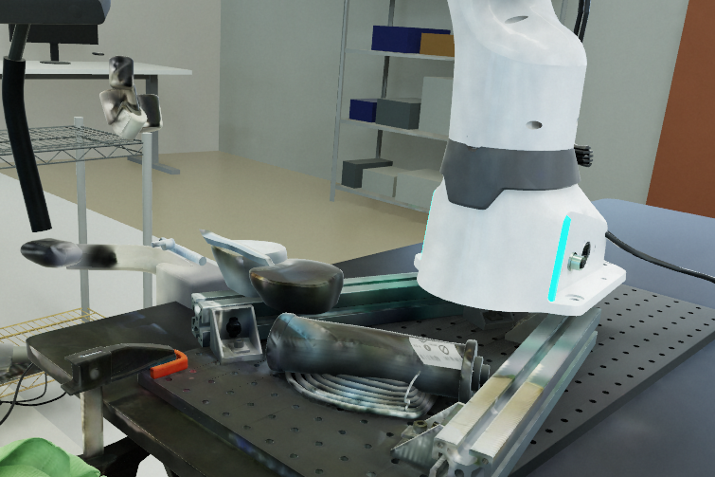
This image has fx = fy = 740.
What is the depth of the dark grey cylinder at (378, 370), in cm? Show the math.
Real size ≈ 17.5 cm
Edge pixels: (266, 354), (480, 385)
Size in the image = sqrt((480 - 266)^2 + (385 - 354)^2) = 216 px
Depth = focal length * real size / size in the image = 740 * 17.5 / 216 = 60.0 cm
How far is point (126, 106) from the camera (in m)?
0.708
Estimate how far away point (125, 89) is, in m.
0.717
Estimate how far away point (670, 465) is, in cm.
55.3
